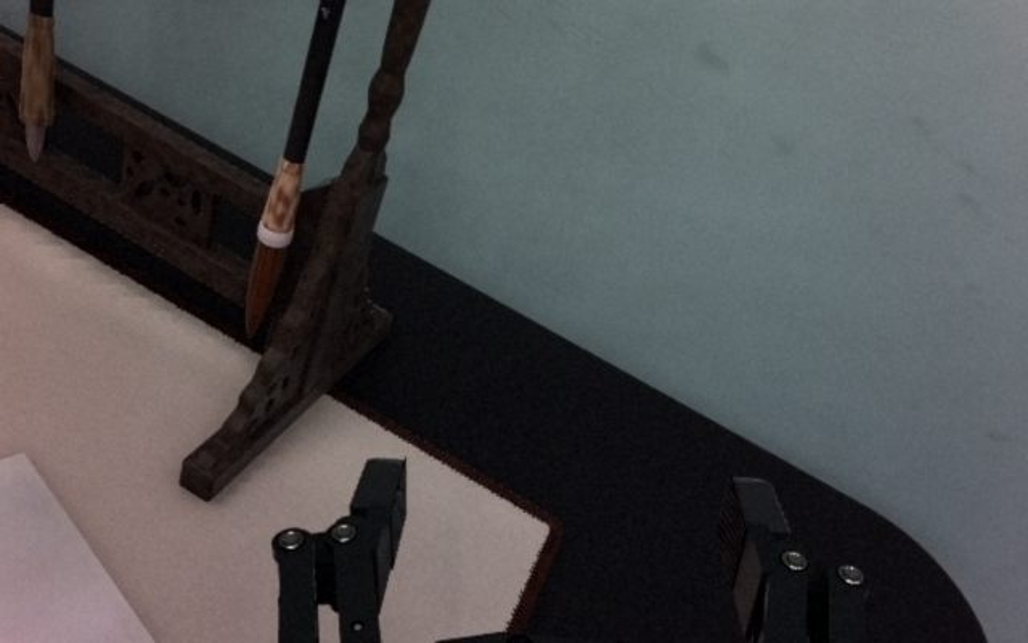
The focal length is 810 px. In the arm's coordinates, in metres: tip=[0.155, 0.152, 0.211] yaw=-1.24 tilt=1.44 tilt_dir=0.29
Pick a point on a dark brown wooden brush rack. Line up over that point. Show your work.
Dark brown wooden brush rack: at (334, 245)
Where the gripper would land: below the picture
Error right in the picture ≈ -0.077 m
Error up in the picture ≈ 0.140 m
Picture right, in the arm's axes = (cos(yaw), sin(yaw)) = (cos(-1.24), sin(-1.24)) = (0.325, -0.946)
Picture up, in the arm's axes = (-sin(yaw), cos(yaw)) = (0.946, 0.325)
Move = error right × picture right + error up × picture up = -0.077 × (0.325, -0.946) + 0.140 × (0.946, 0.325) = (0.107, 0.118) m
Goal = tip + move = (0.155, 0.152) + (0.107, 0.118) = (0.262, 0.270) m
Length of the move = √(0.107² + 0.118²) = 0.159 m
Already lined up (within 0.02 m)? 0.159 ≥ 0.02, so no
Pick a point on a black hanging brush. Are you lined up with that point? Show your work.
Black hanging brush: at (36, 102)
Where the gripper would land: below the picture
Error right in the picture ≈ -0.212 m
Error up in the picture ≈ 0.182 m
Picture right, in the arm's axes = (cos(yaw), sin(yaw)) = (cos(-1.24), sin(-1.24)) = (0.325, -0.946)
Picture up, in the arm's axes = (-sin(yaw), cos(yaw)) = (0.946, 0.325)
Move = error right × picture right + error up × picture up = -0.212 × (0.325, -0.946) + 0.182 × (0.946, 0.325) = (0.103, 0.260) m
Goal = tip + move = (0.155, 0.152) + (0.103, 0.260) = (0.258, 0.412) m
Length of the move = √(0.103² + 0.260²) = 0.280 m
Lined up (within 0.02 m)? 0.280 ≥ 0.02, so no
